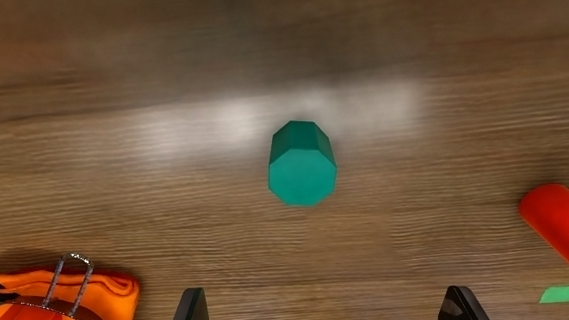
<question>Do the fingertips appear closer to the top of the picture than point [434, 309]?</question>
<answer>Yes.</answer>
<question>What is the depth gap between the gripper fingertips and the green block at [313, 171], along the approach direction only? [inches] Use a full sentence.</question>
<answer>The axial distance from the jaws to the green block at [313, 171] is 2.1 in.</answer>
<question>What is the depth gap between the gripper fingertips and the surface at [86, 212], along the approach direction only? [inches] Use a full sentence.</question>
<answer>The axial distance from the jaws to the surface at [86, 212] is 3.8 in.</answer>
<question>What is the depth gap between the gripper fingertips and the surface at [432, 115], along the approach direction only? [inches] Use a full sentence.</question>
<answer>The axial distance from the jaws to the surface at [432, 115] is 3.7 in.</answer>
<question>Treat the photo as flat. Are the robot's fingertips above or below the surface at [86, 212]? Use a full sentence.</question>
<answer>In the photo, the robot's fingertips are below the surface at [86, 212].</answer>
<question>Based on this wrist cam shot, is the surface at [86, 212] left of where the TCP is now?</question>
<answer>Yes</answer>
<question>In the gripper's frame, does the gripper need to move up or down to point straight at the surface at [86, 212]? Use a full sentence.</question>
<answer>To aim directly at the surface at [86, 212], the end effector must shift, in its own frame, down.</answer>
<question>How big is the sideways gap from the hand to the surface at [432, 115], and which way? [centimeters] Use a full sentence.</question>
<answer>Seen from the wrist camera, the surface at [432, 115] is offset from the fingertips by 7.9 cm right.</answer>
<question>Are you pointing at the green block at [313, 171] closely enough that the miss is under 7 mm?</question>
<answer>No</answer>
